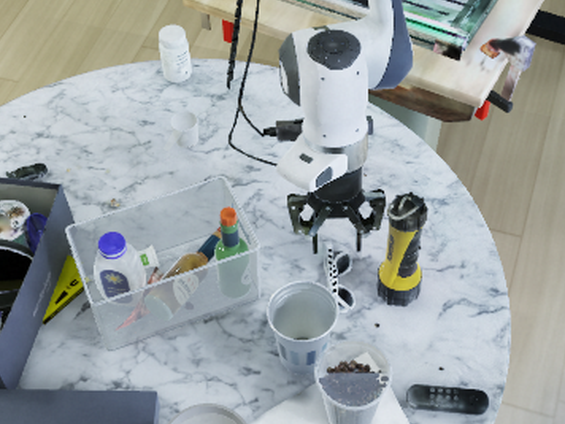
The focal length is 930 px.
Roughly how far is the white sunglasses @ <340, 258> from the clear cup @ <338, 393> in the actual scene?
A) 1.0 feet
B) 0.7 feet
A
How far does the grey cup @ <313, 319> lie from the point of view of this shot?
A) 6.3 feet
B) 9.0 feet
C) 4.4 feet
C
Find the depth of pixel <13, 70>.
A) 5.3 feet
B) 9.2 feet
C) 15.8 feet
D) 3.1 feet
B
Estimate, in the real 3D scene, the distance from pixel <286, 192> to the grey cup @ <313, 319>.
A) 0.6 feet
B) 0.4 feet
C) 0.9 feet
C
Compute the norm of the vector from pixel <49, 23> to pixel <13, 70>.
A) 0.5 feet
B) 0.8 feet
B
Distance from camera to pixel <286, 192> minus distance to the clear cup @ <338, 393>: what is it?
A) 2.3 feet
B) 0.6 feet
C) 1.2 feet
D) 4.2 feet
C
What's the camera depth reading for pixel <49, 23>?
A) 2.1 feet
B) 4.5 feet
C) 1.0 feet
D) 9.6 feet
D
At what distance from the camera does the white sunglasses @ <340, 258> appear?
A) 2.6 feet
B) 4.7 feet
B
